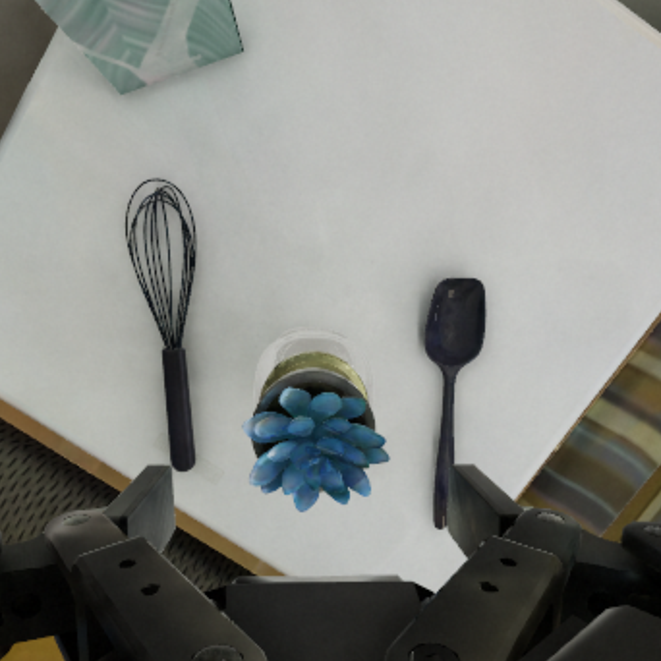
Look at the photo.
**Question:** Compute the up-down displacement of the dark spoon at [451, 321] from the gripper's pointing axis in the end effector's frame. I need it in inches.
**Answer:** Up: 1.9 inches.

**Question:** The surface at [113, 80] — how much sideways and how much up or down to line up? I need it in inches.
**Answer:** Left: 6.4 inches, up: 9.8 inches.

**Question:** What's the distance from the claw tips to the blue succulent? I need it in inches.
**Answer:** 2.0 inches.

